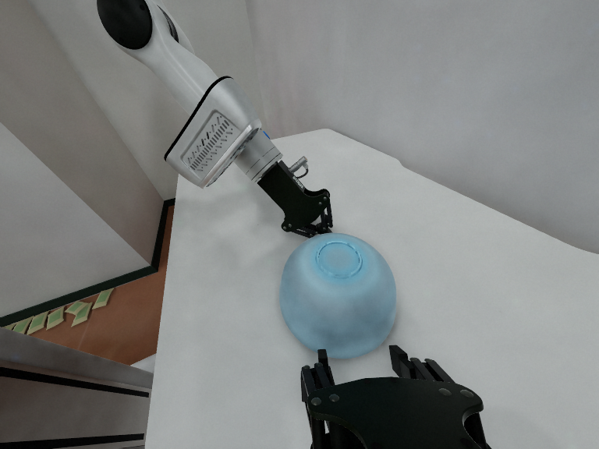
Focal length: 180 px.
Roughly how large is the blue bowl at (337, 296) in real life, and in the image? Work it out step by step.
True size ≈ 12.7 cm
Edges: (279, 295), (396, 295)
Size in pixels = 396 − 279 = 117 px
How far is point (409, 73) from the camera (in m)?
0.43
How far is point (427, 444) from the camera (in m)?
0.07
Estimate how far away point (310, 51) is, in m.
0.74
